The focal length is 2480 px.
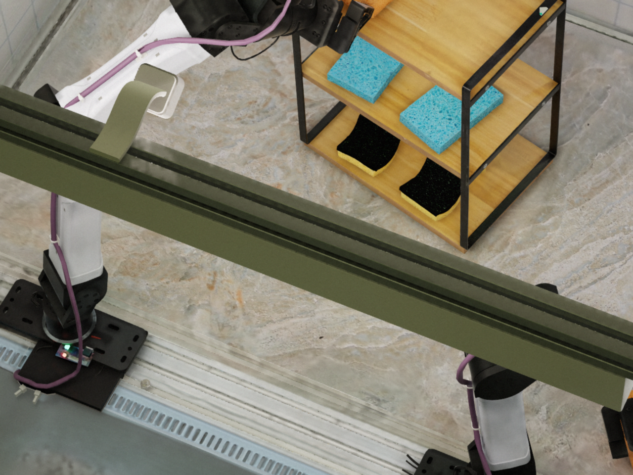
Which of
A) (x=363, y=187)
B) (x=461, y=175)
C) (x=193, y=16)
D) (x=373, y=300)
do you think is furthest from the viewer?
(x=363, y=187)

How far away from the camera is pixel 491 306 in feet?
7.21

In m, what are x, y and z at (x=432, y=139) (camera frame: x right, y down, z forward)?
(0.152, -0.128, 3.244)

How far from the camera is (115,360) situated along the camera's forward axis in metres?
3.28

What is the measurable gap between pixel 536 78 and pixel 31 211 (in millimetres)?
721

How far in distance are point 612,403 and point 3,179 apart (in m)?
1.44

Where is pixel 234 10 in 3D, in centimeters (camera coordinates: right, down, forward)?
(-9.5, -26.4, 289.1)

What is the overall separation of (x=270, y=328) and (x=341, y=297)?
3.352 feet

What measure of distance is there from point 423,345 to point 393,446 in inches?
6.05

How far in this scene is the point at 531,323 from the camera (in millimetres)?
2191

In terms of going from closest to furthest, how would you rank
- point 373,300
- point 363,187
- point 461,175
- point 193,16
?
point 373,300, point 193,16, point 461,175, point 363,187

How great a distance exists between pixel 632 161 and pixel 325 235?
1284 millimetres

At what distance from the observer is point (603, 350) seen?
2.17 metres

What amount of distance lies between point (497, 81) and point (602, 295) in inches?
12.61

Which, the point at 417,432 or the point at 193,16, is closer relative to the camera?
the point at 193,16

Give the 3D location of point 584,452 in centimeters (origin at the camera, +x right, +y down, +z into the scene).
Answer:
(34.7, 27.8, 320.3)

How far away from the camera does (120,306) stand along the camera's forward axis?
335.9 cm

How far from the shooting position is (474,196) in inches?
134.26

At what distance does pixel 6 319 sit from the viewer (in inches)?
130.49

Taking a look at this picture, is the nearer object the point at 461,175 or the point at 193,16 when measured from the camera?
the point at 193,16

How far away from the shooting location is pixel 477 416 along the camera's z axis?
295.2 cm

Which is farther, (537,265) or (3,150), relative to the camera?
(537,265)

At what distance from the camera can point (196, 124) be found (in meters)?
3.51
